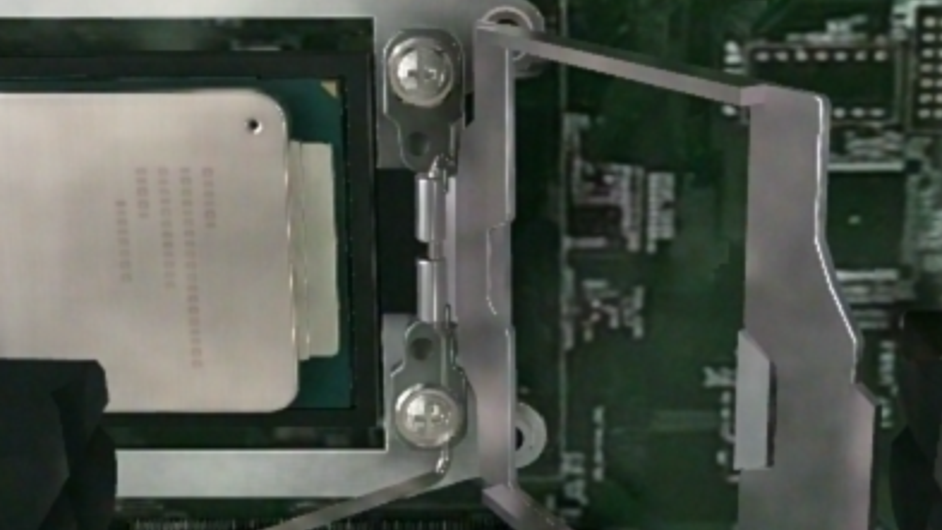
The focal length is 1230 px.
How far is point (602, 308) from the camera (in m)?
0.167
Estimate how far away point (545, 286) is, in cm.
16.6
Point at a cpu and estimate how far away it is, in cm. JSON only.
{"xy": [128, 209], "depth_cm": 15.6}
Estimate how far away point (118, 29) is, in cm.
16.0
